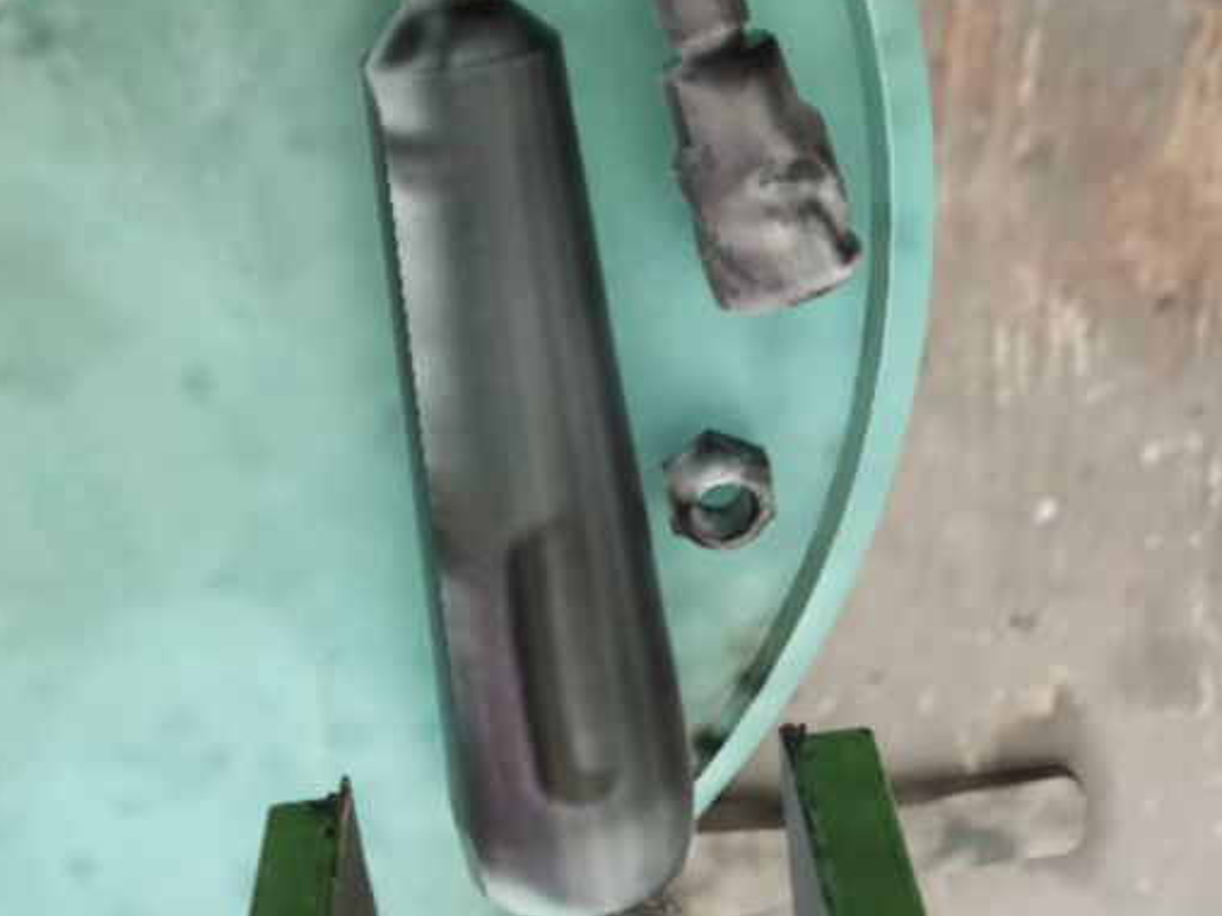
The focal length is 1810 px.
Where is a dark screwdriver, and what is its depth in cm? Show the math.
Pixel: (461, 73)
Edges: (395, 377), (619, 350)
Size in the image = sqrt((619 - 395)^2 + (377 - 350)^2) = 226 px
Physical size ≈ 1.9 cm
Distance = focal length * physical size / size in the image = 1810 * 1.9 / 226 = 15.2 cm
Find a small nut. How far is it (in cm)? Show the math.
Pixel: (714, 529)
Edges: (710, 429), (726, 551)
Size in the image = sqrt((726 - 710)^2 + (551 - 429)^2) = 123 px
Physical size ≈ 1.1 cm
Distance = focal length * physical size / size in the image = 1810 * 1.1 / 123 = 16.2 cm
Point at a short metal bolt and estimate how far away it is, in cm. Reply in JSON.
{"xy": [741, 87], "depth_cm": 14.7}
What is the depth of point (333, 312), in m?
0.164
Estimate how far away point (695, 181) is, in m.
0.150
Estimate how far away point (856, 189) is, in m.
0.163
